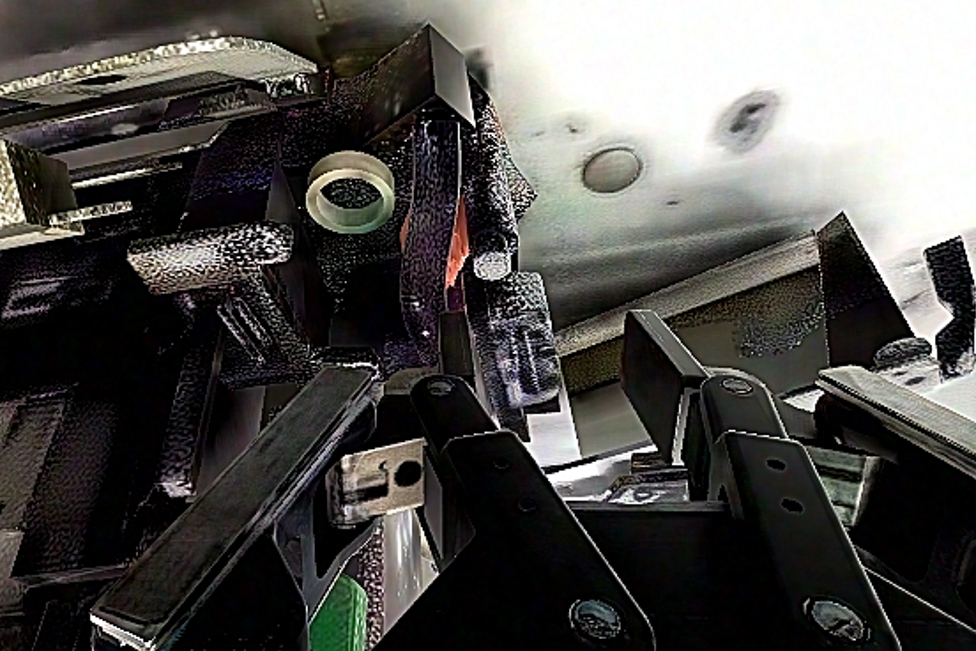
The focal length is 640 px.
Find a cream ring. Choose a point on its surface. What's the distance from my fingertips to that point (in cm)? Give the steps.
Where the fingertips would meet: at (542, 341), depth ≈ 16.8 cm
Cream ring: at (372, 214), depth ≈ 24.4 cm
Ahead = object depth - fingertip depth = 24.4 - 16.8 = 7.6 cm
Right of the fingertips ≈ -5.0 cm
Down from the fingertips ≈ -3.8 cm
Straight-line distance = √(ahead² + right² + down²) = √(7.6² + (-5.0)² + (-3.8)²) = 9.9 cm
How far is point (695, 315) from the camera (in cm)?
36.5
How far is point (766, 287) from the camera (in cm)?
35.1
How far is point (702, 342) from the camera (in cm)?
35.4
